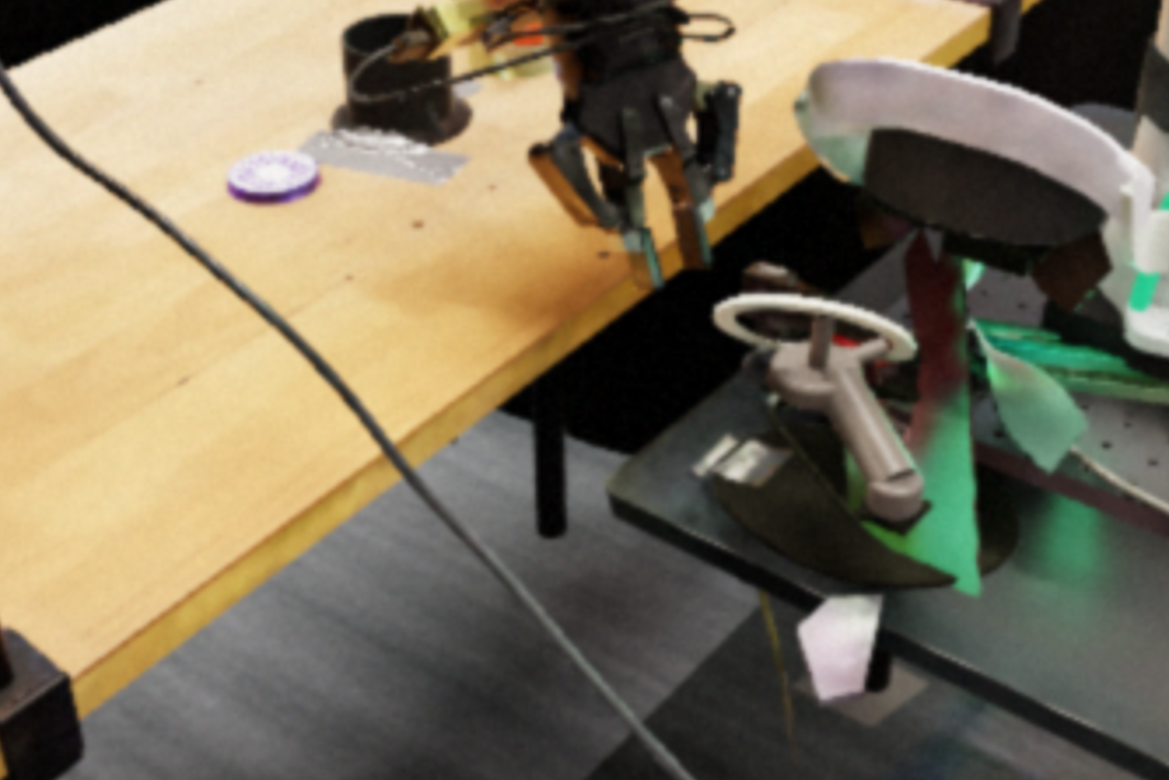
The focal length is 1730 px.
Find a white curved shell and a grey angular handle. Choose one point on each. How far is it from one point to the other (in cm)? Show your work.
White curved shell: pixel (883, 113), depth ≈ 83.0 cm
Grey angular handle: pixel (792, 379), depth ≈ 84.8 cm
Difference in the image plane ≈ 13.3 cm
Depth difference = 84.8 - 83.0 = 1.8 cm
Total distance = √(difference in the image plane² + depth difference²) = √(13.3² + 1.8²) = 13.4 cm
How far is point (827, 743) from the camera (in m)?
1.93
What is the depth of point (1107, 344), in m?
0.96
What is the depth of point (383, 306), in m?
1.09
